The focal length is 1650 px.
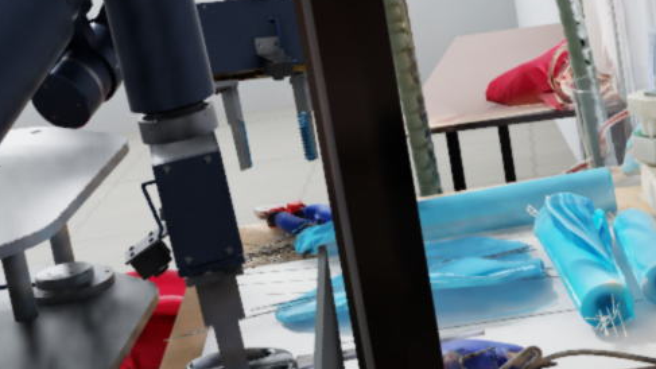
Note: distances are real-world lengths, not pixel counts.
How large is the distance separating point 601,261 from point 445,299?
6.05 inches

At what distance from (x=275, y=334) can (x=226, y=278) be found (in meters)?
0.319

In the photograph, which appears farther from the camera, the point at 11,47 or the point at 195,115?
the point at 195,115

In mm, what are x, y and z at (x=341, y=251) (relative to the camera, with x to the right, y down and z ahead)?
(7, 34, 844)

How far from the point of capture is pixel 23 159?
1476mm

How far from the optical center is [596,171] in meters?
1.537

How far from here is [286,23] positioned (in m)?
1.704

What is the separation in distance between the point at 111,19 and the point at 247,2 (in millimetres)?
649

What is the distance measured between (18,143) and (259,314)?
0.324 m

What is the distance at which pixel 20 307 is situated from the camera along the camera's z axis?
4.869 feet

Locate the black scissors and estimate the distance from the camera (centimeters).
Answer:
(271, 365), 110.1 centimeters

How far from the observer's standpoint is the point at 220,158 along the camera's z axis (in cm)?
100.4

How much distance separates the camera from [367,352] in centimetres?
88.2

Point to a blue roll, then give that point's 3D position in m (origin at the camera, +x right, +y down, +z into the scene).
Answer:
(558, 226), at (0.188, 0.035, 1.346)

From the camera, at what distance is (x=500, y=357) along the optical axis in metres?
1.165

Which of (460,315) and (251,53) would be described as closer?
(460,315)

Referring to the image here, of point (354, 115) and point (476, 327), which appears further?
point (476, 327)

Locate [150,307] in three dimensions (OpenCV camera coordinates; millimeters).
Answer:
(-159, 110, 1475)

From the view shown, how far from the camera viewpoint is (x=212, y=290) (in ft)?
3.499
